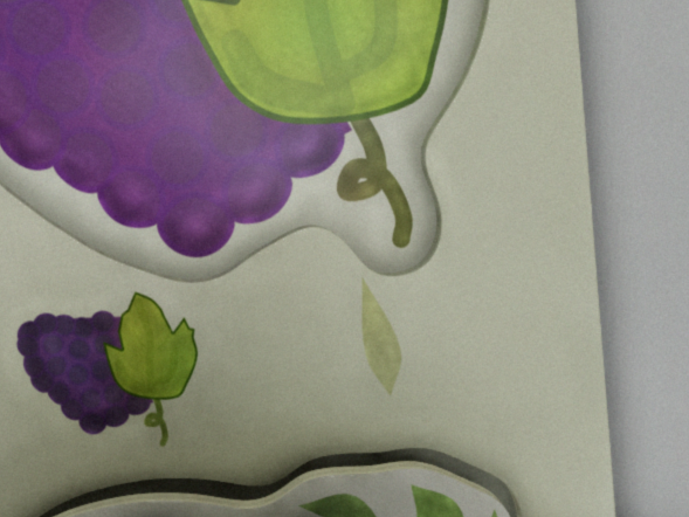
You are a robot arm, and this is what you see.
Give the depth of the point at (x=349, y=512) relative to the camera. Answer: roughly 172 mm
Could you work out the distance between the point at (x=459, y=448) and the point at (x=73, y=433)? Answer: roughly 48 mm
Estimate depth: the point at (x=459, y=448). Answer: roughly 180 mm
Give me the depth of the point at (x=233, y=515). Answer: roughly 171 mm
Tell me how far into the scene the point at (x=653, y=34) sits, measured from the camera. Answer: roughly 186 mm
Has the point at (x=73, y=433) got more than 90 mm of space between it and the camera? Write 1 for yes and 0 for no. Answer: 1
